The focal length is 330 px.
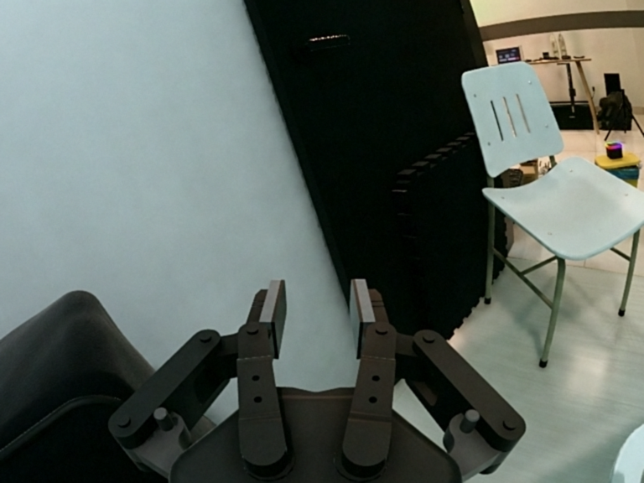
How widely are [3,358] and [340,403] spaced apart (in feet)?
1.073

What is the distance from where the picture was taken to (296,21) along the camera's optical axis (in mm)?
542

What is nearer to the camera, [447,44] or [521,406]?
[521,406]

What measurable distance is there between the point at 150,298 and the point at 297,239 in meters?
0.325

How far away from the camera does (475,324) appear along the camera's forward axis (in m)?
1.040

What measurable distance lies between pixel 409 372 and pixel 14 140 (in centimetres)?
55.0

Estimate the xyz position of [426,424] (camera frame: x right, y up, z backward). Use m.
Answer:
(0.281, -0.493, -0.772)

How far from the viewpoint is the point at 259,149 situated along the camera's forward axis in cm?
61.3

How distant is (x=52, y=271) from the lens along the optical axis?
0.380 meters

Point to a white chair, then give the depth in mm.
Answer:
(573,227), 671 mm

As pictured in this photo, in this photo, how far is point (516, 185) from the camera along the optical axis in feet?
4.606

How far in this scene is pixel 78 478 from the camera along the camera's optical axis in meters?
0.126

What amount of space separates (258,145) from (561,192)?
895 millimetres

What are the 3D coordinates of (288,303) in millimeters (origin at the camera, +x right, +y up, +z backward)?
(-73, -134, -702)

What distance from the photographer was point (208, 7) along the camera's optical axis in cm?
48.9

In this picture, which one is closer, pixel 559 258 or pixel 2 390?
pixel 2 390

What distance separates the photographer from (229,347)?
4.91 inches

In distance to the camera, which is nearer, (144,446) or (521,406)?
(144,446)
